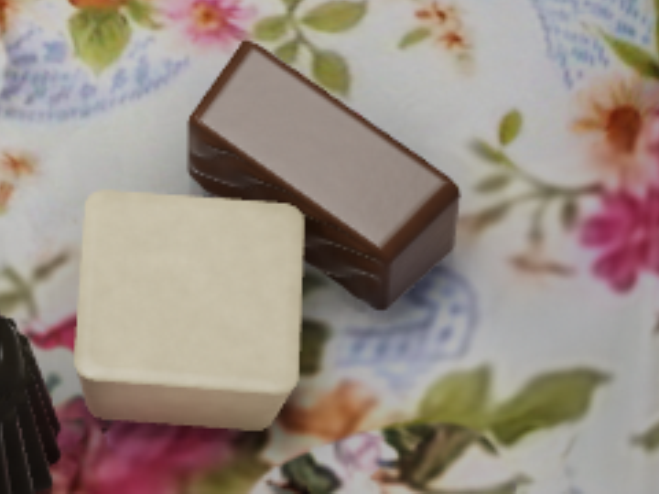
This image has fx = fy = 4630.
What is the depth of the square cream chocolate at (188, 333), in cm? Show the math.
Physical span ~ 2.8 cm
Endpoints: (182, 425), (197, 198)
Span in pixels = sqrt((197 - 182)**2 + (425 - 198)**2) = 227 px
Depth = focal length * physical span / span in pixels = 4630 * 2.8 / 227 = 57.1 cm
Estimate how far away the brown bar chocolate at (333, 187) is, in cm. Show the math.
Physical span ~ 3.7 cm
Endpoints: (203, 96), (439, 262)
Span in pixels = sqrt((439 - 203)**2 + (262 - 96)**2) = 289 px
Depth = focal length * physical span / span in pixels = 4630 * 3.7 / 289 = 59.3 cm
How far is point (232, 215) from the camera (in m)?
0.579
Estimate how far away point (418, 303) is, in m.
0.592
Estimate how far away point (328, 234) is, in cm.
58.1
